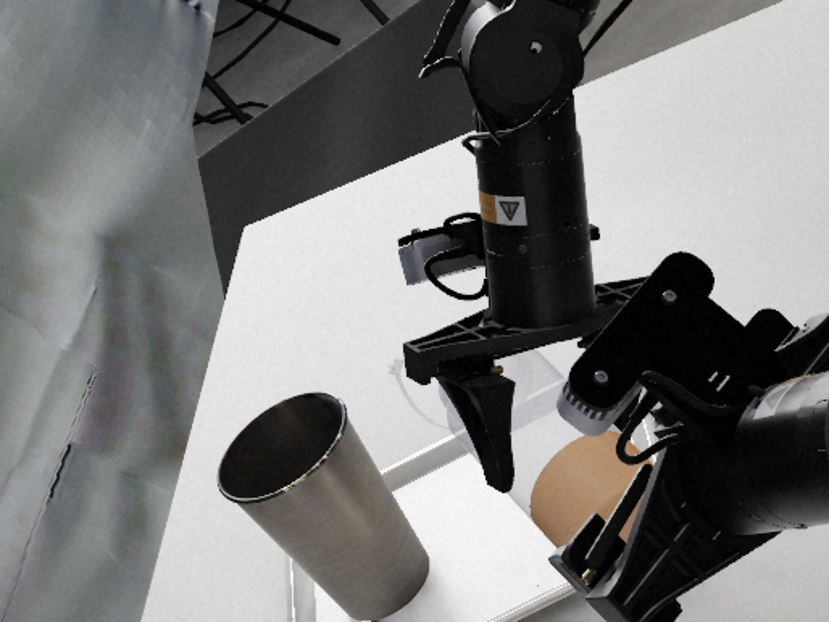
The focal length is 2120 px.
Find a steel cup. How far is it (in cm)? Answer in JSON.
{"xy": [360, 566], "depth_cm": 123.1}
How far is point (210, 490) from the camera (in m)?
1.469
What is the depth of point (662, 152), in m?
1.516
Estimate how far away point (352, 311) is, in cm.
155.8
